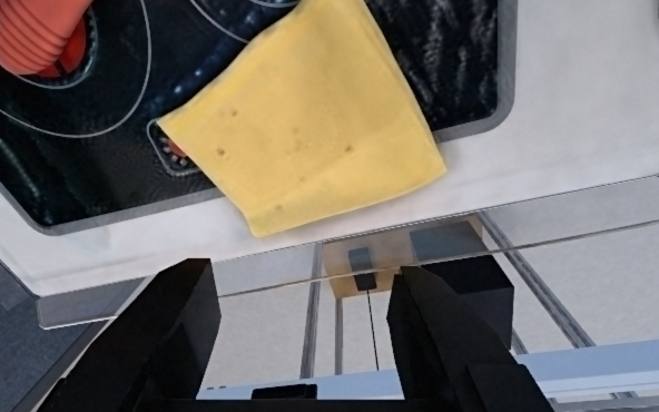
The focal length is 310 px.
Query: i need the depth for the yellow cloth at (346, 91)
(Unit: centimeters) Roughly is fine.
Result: 14 cm
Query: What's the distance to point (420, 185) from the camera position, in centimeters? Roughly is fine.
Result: 16 cm
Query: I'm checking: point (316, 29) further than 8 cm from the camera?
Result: Yes
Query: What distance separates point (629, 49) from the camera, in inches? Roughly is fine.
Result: 5 in
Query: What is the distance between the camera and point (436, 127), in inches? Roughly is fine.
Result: 6 in
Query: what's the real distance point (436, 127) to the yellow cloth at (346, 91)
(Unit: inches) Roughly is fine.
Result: 2 in
